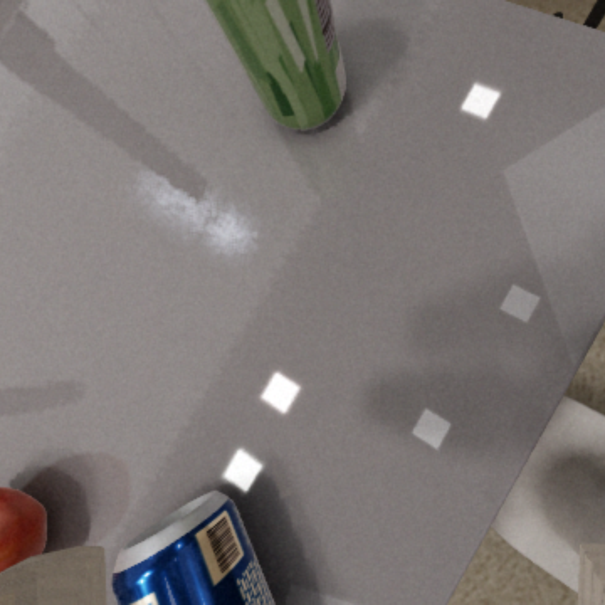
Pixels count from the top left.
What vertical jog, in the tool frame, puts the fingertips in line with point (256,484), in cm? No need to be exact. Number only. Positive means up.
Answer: -6
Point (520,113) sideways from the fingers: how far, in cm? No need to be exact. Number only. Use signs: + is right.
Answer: +12
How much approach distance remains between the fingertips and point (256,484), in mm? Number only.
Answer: 125
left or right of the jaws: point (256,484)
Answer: left
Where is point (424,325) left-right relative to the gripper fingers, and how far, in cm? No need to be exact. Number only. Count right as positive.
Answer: +5
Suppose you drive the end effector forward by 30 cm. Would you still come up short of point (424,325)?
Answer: no
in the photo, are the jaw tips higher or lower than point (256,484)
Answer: lower
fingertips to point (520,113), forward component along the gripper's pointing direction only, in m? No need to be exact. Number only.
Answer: 0.14
